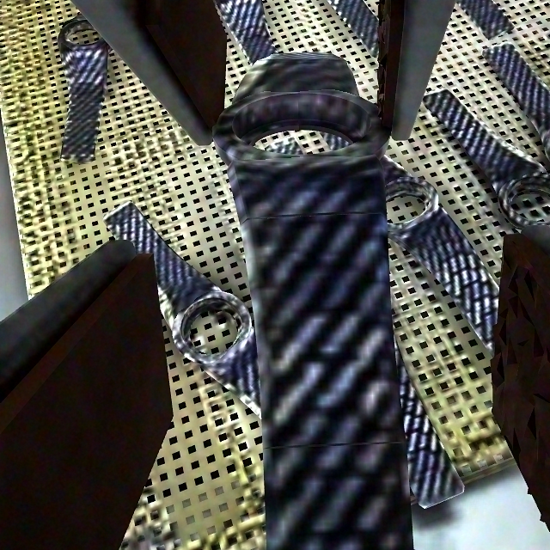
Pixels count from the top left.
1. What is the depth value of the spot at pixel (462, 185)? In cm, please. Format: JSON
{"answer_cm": 34.3}
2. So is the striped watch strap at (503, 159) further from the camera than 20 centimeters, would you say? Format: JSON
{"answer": true}
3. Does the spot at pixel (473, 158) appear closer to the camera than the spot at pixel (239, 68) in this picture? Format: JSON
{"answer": true}
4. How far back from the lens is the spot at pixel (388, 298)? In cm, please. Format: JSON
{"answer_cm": 10.0}
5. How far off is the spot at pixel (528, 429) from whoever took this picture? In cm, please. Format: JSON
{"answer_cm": 6.9}
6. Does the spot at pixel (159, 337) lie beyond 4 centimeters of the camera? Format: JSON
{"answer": true}
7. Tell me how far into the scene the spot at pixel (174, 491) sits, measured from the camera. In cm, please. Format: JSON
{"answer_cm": 27.0}
